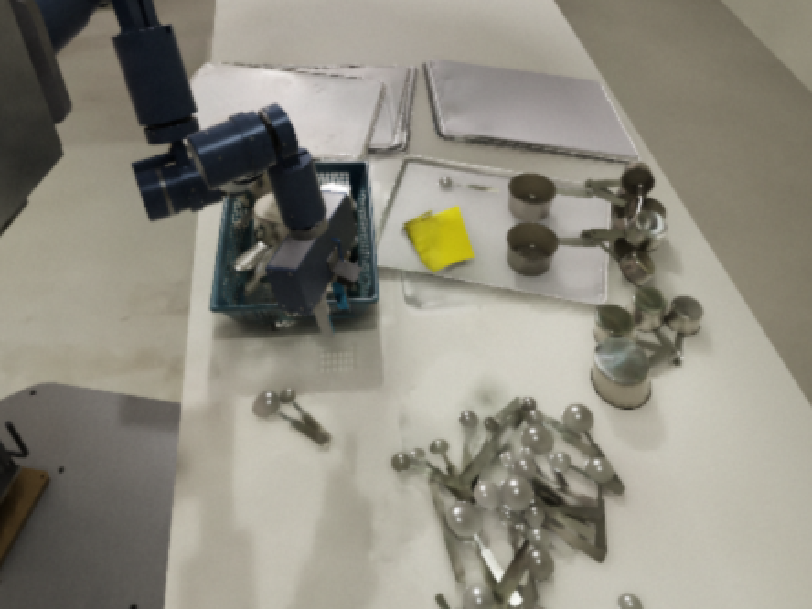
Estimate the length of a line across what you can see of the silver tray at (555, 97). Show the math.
Actual span ≈ 40.6 cm
Opposite edges: (435, 95), (621, 122)
Apparent span = √((621 - 435)² + (122 - 95)²) = 188 px
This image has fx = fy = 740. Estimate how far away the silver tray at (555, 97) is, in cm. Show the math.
Distance from the camera = focal length · actual span / apparent span = 740 · 40.6 / 188 = 159.8 cm
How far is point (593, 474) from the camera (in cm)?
98.1
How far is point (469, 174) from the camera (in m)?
1.46
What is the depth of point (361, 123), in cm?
151.7
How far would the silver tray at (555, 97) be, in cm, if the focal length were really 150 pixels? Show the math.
Distance from the camera = focal length · actual span / apparent span = 150 · 40.6 / 188 = 32.4 cm
